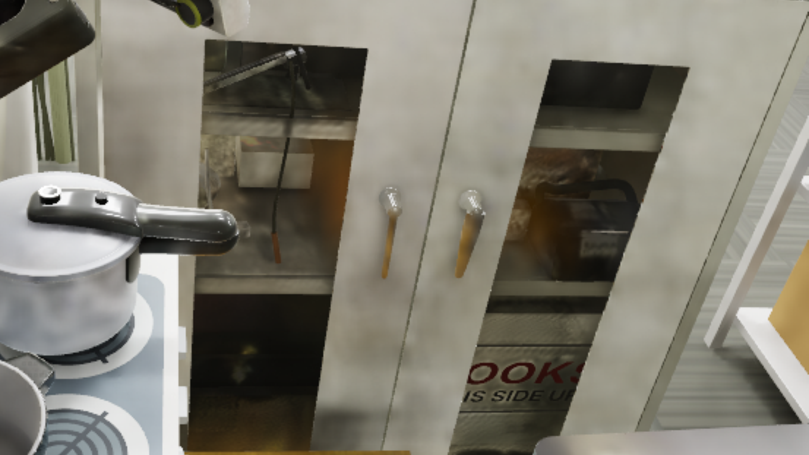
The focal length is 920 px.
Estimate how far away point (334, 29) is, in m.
1.067
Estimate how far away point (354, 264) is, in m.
1.261
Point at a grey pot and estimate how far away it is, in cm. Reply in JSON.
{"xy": [22, 271], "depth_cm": 61.6}
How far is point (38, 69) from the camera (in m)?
0.419
